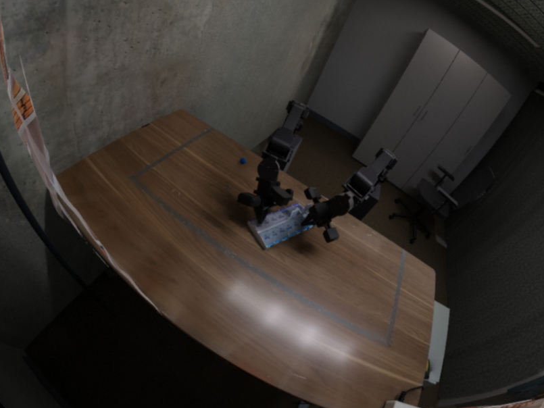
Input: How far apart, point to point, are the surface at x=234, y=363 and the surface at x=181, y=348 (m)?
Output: 0.875 m
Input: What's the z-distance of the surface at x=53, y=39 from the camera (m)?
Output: 0.351 m
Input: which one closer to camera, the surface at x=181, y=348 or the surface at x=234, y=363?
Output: The surface at x=234, y=363
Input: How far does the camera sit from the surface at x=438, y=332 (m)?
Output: 1.347 m
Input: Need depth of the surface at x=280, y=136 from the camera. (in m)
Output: 0.700 m
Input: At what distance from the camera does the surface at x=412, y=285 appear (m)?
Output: 0.847 m
